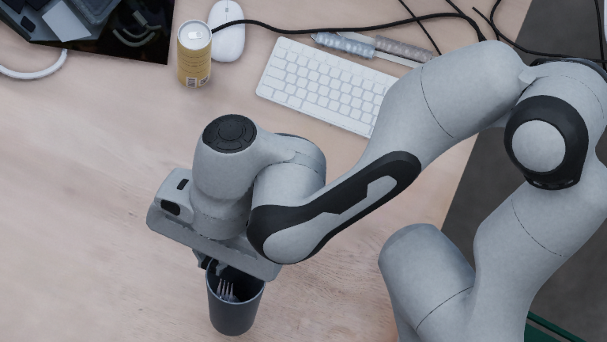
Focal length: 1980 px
(1) Estimate depth: the white keyboard at [356, 103].
Solution: 3.14 m
(2) I'd like to know the distance between the white computer mouse at [223, 43] and the white keyboard at [356, 103].
Solution: 0.23 m
(3) What is the depth value of the knife at [350, 47]?
Solution: 3.18 m
(4) camera to the white computer mouse at [223, 43] distance pls
Solution: 3.16 m
(5) depth of the yellow can at [190, 70]
Solution: 3.08 m
(6) Measure how far the yellow can at [190, 70] and the knife at [350, 47] are from each other.
Solution: 0.27 m
(7) How far back from the lens is pixel [371, 115]?
Solution: 3.13 m
